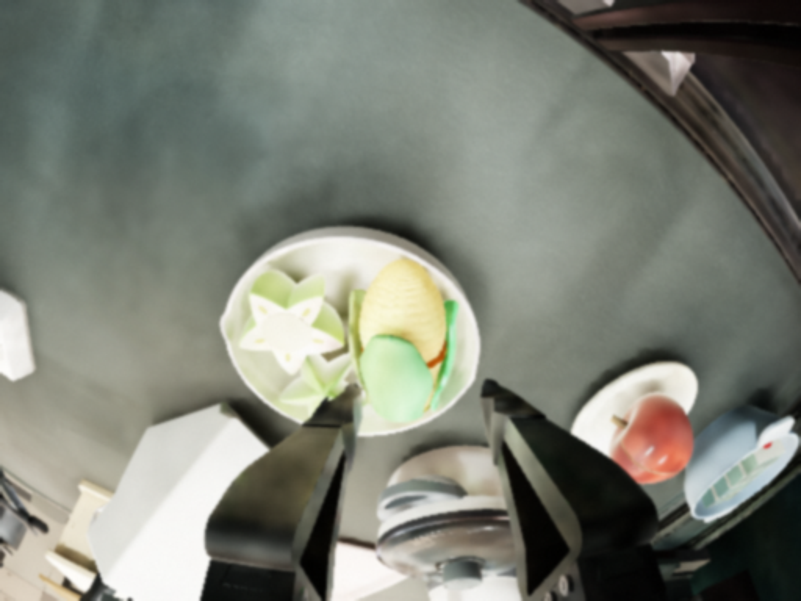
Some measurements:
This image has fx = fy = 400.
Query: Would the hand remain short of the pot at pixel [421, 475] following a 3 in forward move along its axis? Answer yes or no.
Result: no
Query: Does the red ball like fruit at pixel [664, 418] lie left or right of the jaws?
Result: right
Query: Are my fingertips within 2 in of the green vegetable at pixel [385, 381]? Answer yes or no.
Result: yes
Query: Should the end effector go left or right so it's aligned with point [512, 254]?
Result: right
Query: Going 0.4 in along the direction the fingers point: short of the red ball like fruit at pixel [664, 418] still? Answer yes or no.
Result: yes
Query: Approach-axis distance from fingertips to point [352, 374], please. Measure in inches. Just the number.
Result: 2.5
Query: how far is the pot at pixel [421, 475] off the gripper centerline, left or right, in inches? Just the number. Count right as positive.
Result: 0.3
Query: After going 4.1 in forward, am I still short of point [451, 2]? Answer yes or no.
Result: no
